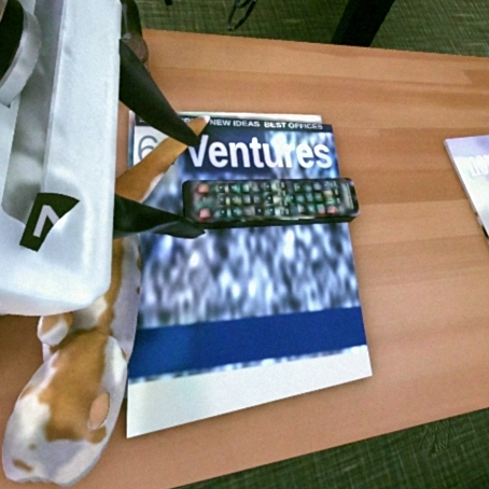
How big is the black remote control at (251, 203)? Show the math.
Actual size ≈ 16.4 cm
Endpoints: (183, 205), (357, 201)
Size in pixels = √((357 − 183)² + (205 − 201)²) = 174 px
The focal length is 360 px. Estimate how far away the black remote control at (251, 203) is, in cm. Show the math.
Distance from the camera = focal length × actual size / size in pixels = 360 × 16.4 / 174 = 33.9 cm
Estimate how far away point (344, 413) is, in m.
0.310
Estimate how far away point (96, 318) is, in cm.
25.0
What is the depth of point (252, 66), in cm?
43.4
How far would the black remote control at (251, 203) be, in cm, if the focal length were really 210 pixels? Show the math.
Distance from the camera = focal length × actual size / size in pixels = 210 × 16.4 / 174 = 19.8 cm
